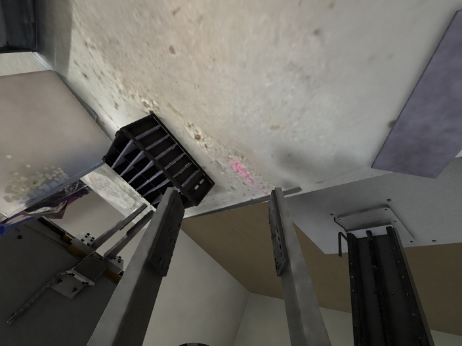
Only counting the approach direction, the spot at (33, 90) is forward of the fingertip plane by 17.8 centimeters.
Only counting the approach direction, the spot at (78, 149) is forward of the fingertip plane by 15.2 centimeters.
The spot at (67, 116) lies roughly 31.5 centimeters from the fingertips.
The left/right displacement of the spot at (33, 90) relative to the tool tip is 27.8 centimeters left.
